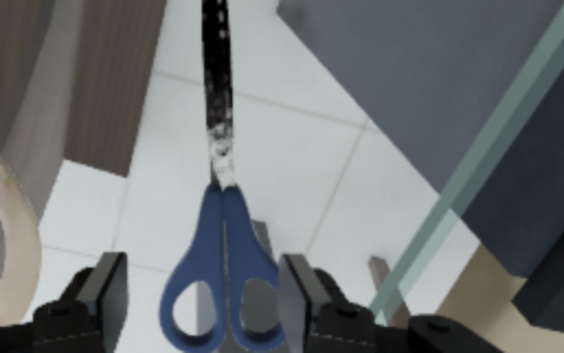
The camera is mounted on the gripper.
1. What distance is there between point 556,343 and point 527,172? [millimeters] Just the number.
656
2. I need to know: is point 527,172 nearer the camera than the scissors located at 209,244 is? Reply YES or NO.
NO
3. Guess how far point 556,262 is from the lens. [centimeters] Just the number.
25.2
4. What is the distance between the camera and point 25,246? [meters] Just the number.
0.197
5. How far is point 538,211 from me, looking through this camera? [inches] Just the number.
10.1
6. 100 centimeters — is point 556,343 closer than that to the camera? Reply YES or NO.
YES
